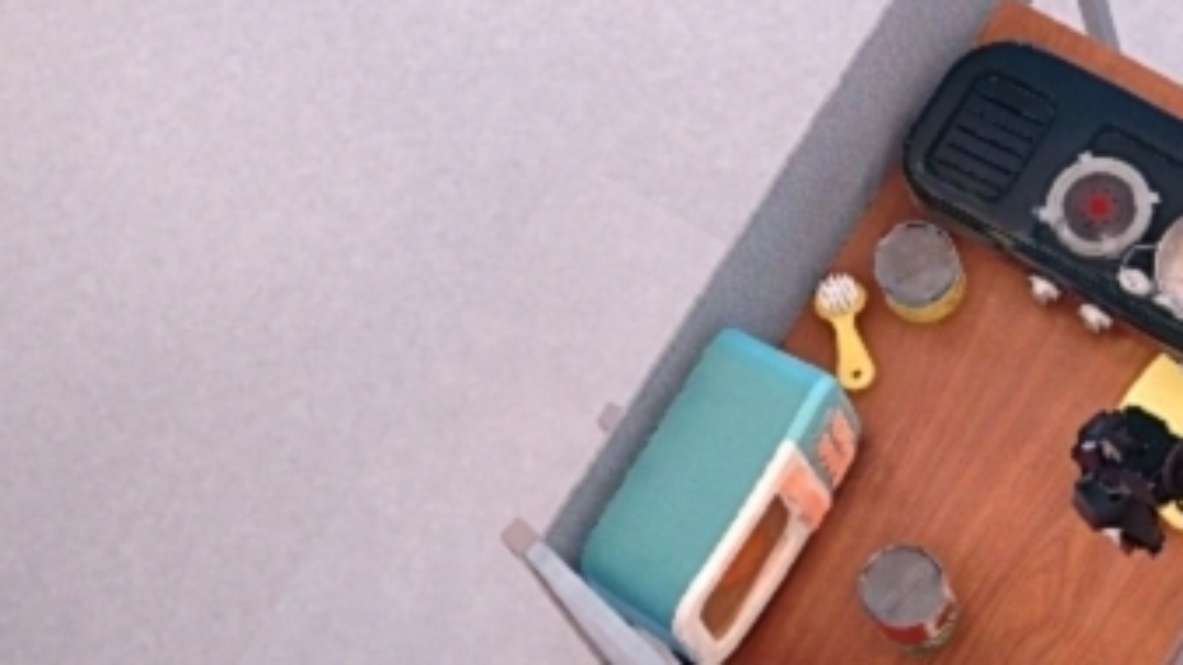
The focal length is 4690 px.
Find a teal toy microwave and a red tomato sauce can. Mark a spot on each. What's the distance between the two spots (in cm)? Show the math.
Teal toy microwave: at (715, 439), depth ≈ 357.7 cm
Red tomato sauce can: at (897, 579), depth ≈ 358.4 cm
Difference in the image plane ≈ 17.6 cm
Depth difference = 358.4 - 357.7 = 0.7 cm
Distance = sqrt(difference in the image plane^2 + depth difference^2) = sqrt(17.6^2 + 0.7^2) = 17.6 cm
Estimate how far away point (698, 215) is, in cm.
459.0
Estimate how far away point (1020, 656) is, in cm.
361.5
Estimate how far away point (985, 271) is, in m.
3.739
